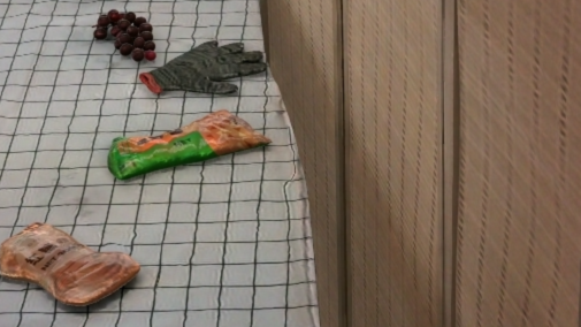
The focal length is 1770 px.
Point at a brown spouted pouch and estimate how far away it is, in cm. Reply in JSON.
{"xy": [52, 249], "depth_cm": 207.6}
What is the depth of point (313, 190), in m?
2.821
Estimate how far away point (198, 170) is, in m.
2.258
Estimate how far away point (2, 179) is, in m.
2.273
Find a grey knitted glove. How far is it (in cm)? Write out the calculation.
Position in the image: (203, 80)
Edges: (162, 66), (266, 68)
Span in the image = sqrt((266 - 162)^2 + (68 - 66)^2) = 104 px
Real span: about 14.8 cm
Distance from the camera = focal length * real span / span in the image = 1770 * 14.8 / 104 = 251.9 cm
